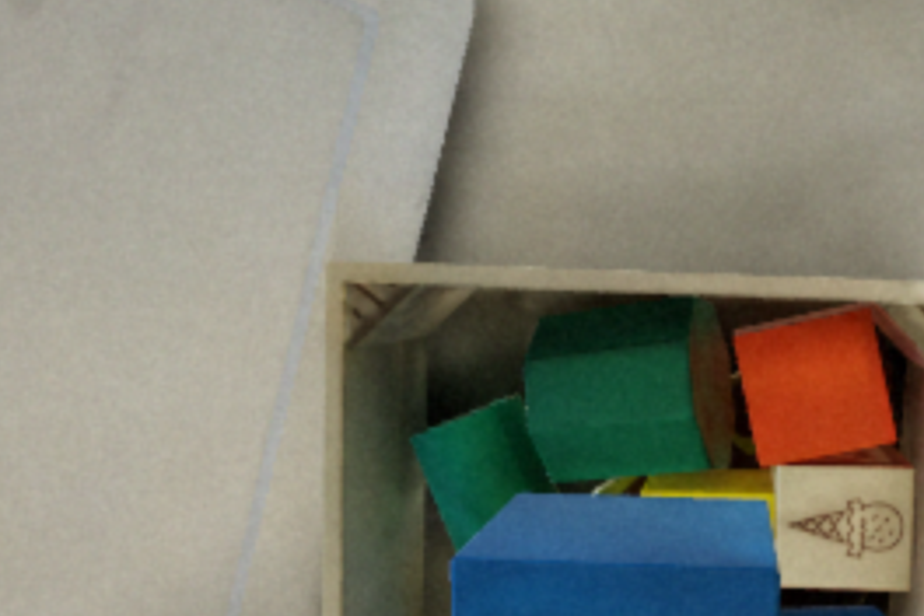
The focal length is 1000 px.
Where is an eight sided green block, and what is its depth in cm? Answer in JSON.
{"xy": [582, 386], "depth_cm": 21.6}
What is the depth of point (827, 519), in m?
0.214
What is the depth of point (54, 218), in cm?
21.6
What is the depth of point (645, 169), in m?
0.254
